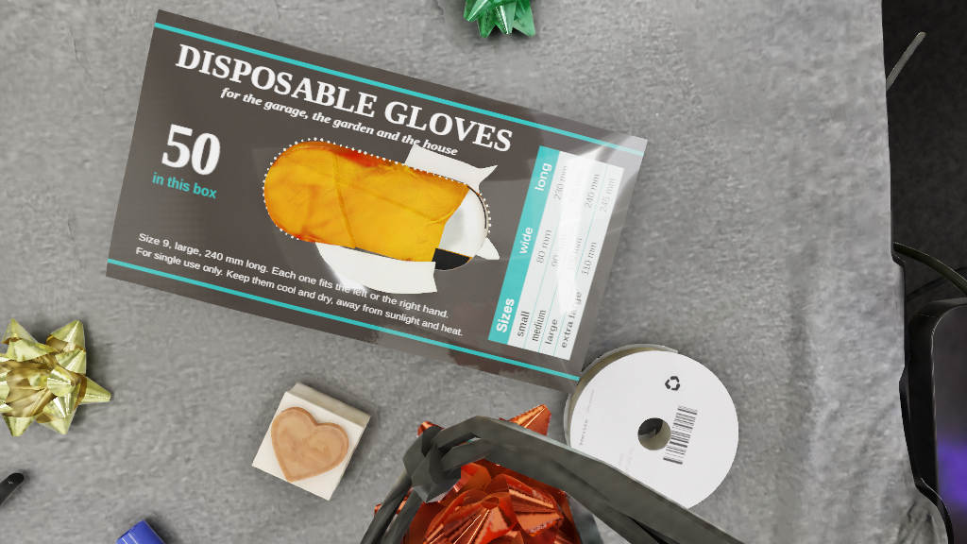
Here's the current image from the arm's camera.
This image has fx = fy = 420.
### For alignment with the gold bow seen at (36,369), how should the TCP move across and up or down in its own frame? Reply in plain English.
To center the gold bow seen at (36,369) on the tool axis, the gripper moves 27.0 cm to the left and 1.7 cm up.

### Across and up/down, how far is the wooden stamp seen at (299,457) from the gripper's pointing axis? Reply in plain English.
Move the gripper 10.9 cm to the left and 3.4 cm down.

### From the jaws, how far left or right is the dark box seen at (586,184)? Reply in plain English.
4.8 cm to the right, roughly.

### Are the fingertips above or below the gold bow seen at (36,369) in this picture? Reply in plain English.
The fingertips appear below the gold bow seen at (36,369) in the picture.

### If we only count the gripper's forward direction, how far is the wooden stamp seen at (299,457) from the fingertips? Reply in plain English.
Still 10.1 cm.

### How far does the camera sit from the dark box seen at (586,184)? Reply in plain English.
Around 20.2 cm.

